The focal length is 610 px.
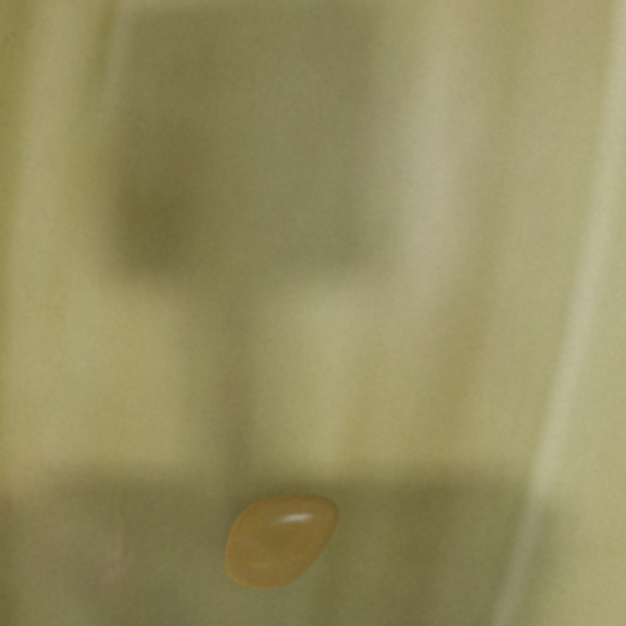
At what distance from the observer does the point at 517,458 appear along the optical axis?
0.305ft

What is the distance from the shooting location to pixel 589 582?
0.312ft

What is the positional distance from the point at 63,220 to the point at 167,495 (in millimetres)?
48

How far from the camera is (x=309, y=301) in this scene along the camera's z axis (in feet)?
0.301

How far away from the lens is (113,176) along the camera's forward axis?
0.298ft

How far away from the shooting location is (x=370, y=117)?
88mm

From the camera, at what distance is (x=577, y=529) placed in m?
0.094

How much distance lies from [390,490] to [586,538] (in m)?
0.037

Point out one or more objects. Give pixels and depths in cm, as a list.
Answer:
- brown gemstone (287, 547): 9.0 cm

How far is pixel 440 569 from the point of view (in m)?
0.096

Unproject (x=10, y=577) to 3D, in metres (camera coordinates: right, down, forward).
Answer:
(-0.060, 0.049, 0.100)

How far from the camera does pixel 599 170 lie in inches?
3.43

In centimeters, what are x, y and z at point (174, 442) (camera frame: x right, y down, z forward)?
(-2.3, 2.0, 9.5)

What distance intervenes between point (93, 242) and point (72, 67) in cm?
2.9

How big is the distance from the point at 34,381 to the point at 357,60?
7.3cm
